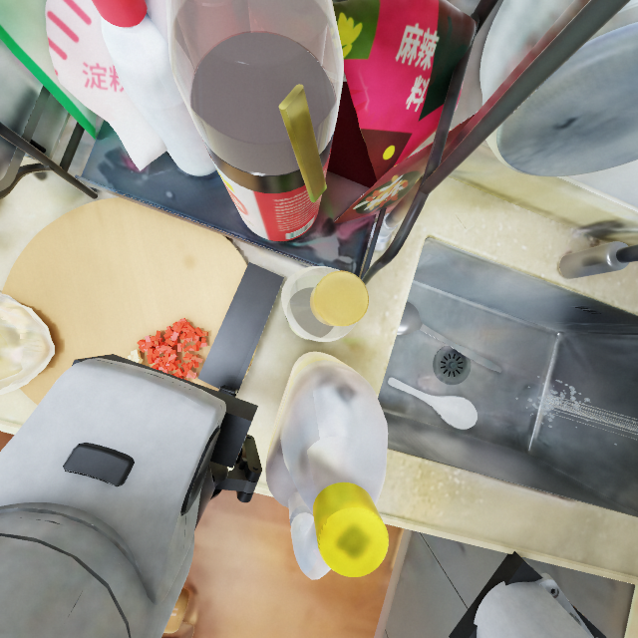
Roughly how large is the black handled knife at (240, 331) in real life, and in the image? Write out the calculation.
Physical size ≈ 18.0 cm
Edge pixels: (216, 387), (268, 270)
Size in the image = √((268 − 216)² + (387 − 270)²) = 128 px
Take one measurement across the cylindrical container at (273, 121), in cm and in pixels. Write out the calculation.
Physical size ≈ 9.0 cm
Edge pixels: (193, 121), (335, 121)
Size in the image = 335 − 193 = 142 px
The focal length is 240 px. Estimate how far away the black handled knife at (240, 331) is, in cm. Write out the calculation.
Depth = focal length × physical size ÷ size in the image = 240 × 18.0 ÷ 128 = 33.8 cm
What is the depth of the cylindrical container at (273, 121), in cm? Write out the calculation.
Depth = focal length × physical size ÷ size in the image = 240 × 9.0 ÷ 142 = 15.2 cm
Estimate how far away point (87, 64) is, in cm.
21.6
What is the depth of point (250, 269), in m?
0.34
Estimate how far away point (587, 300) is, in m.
0.45
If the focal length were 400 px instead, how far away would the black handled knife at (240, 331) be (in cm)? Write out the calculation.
Depth = focal length × physical size ÷ size in the image = 400 × 18.0 ÷ 128 = 56.2 cm
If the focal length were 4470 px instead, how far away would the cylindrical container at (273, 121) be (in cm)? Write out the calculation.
Depth = focal length × physical size ÷ size in the image = 4470 × 9.0 ÷ 142 = 283.3 cm
